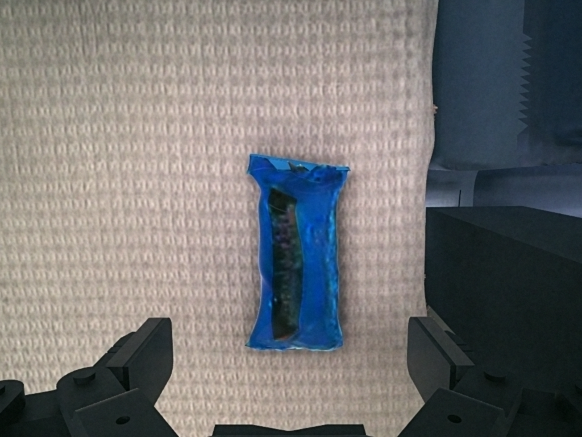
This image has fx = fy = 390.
1. I need the distance from the fingertips to the blue packet at <303, 322>.
About 0.083 meters
2. What translation, sideways and vertical only, points the jaws at point <140, 157>?
Left by 0.093 meters; up by 0.068 meters
3. How far must the arm move sideways so the gripper is aligned with point <503, 328>?
Right by 0.196 meters
4. Is point <25, 187> left or right of the robot hand?
Left
5. How far must the jaws travel forward to reach the level of point <503, 328>?
About 0.206 meters
6. How far must I push the gripper forward so the fingertips line up with point <140, 157>?
About 0.106 meters
7. How far does the hand have to reach forward to get level with point <25, 187>?
About 0.107 meters
